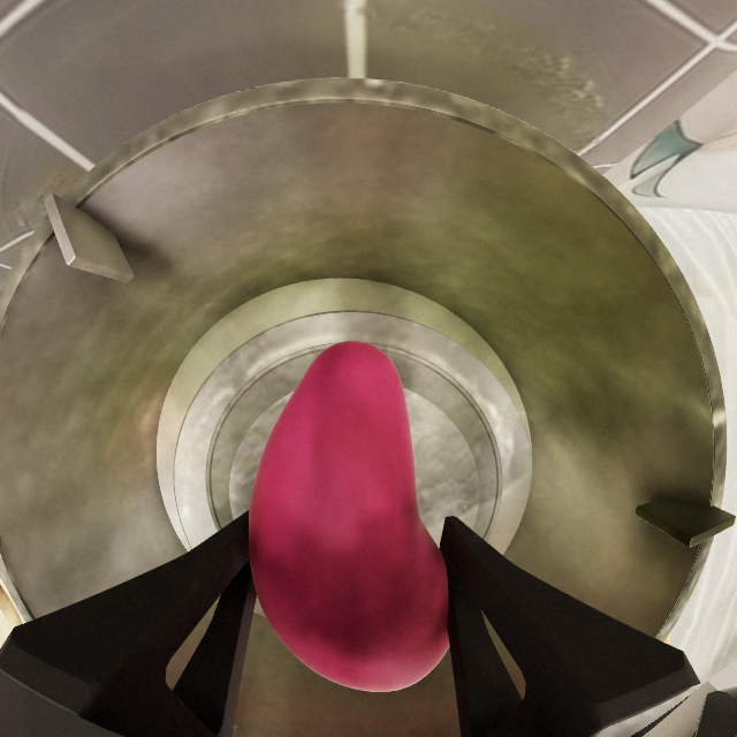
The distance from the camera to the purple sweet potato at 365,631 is 70 millimetres.
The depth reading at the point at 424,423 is 149 millimetres.
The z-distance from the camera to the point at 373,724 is 108 millimetres.
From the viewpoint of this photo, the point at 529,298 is 114 millimetres away.
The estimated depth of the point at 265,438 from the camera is 148 millimetres.
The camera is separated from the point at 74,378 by 101 millimetres.
